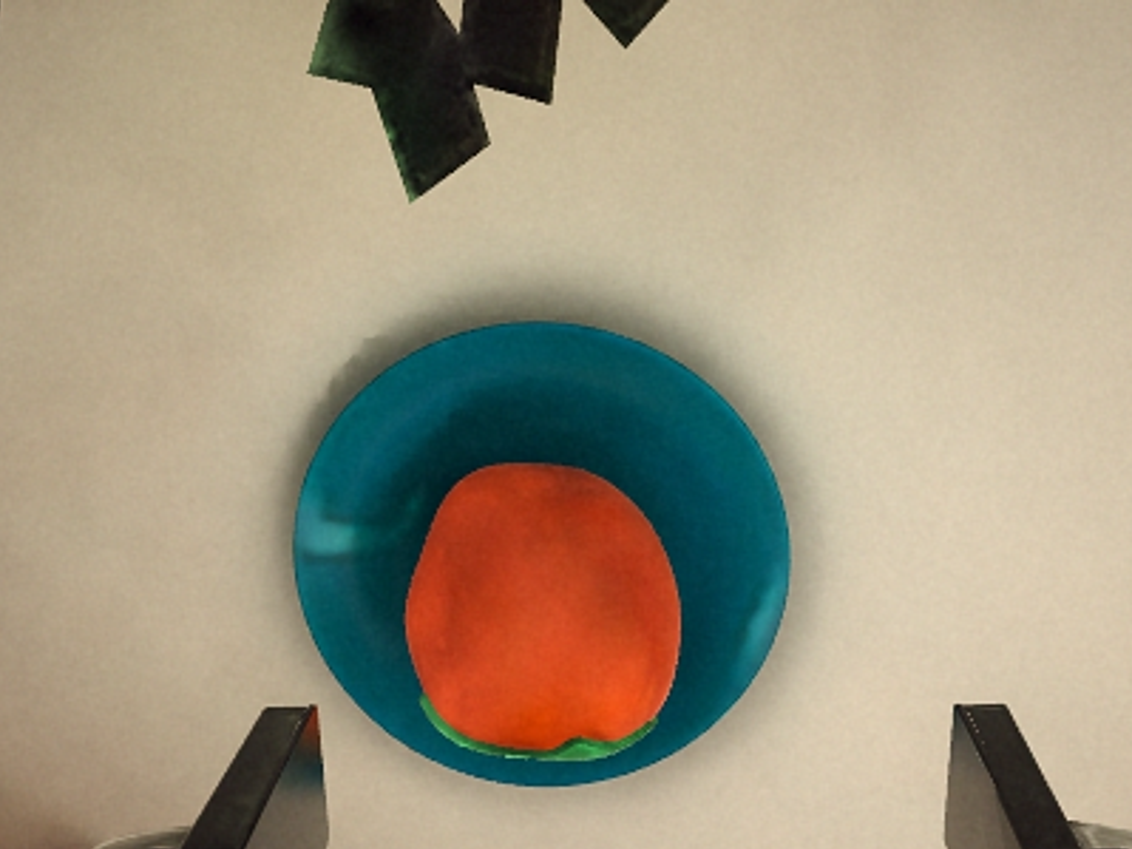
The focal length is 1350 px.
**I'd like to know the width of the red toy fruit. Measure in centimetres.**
5.0

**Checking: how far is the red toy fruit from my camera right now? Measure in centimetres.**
23.1

